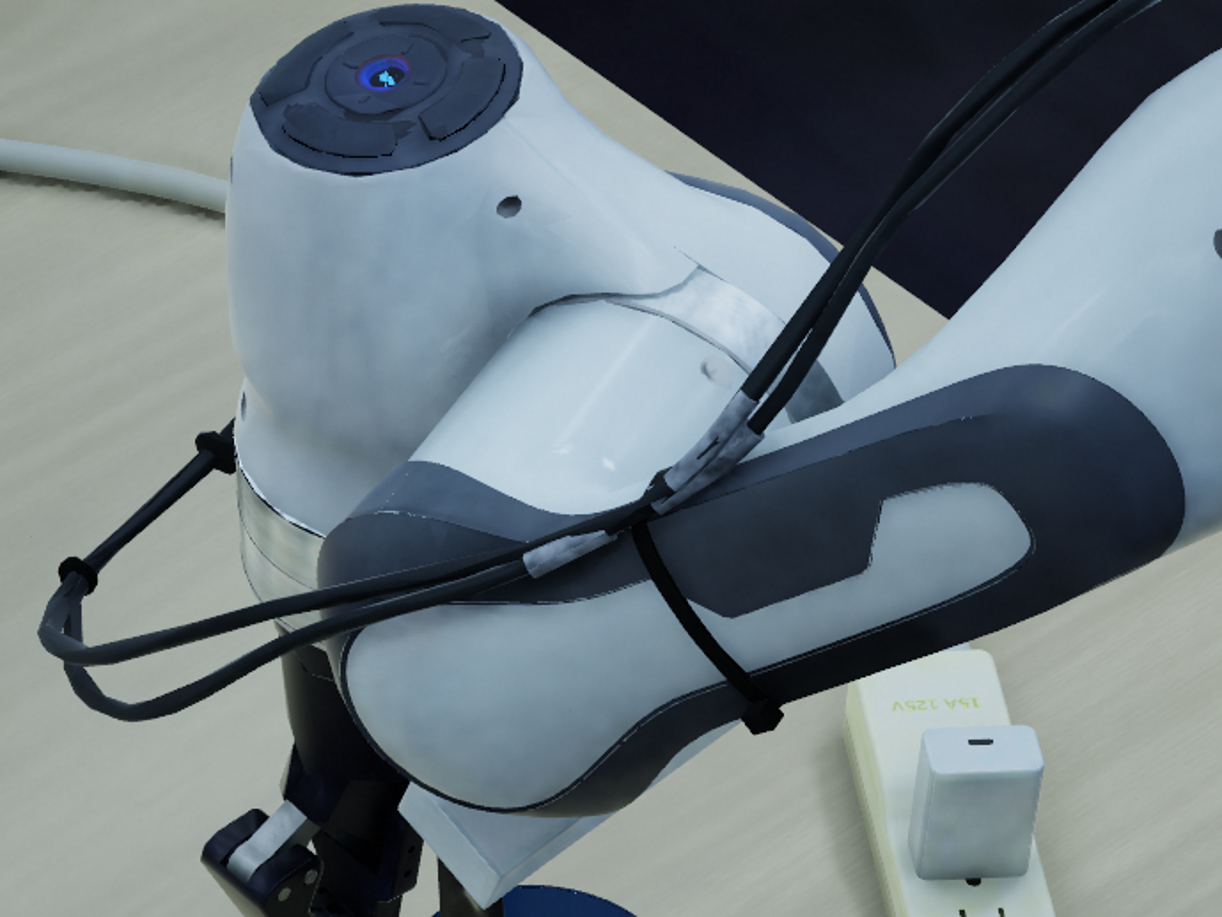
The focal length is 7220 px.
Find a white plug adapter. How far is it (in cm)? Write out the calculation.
Position in the image: (951, 788)
Endpoints: (911, 802), (1038, 802)
Span in the image = 1038 - 911 = 127 px
Real span ≈ 4.2 cm
Distance from the camera = focal length * real span / span in the image = 7220 * 4.2 / 127 = 238.8 cm
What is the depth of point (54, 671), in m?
2.40
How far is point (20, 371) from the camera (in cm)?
250.1
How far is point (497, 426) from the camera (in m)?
1.79
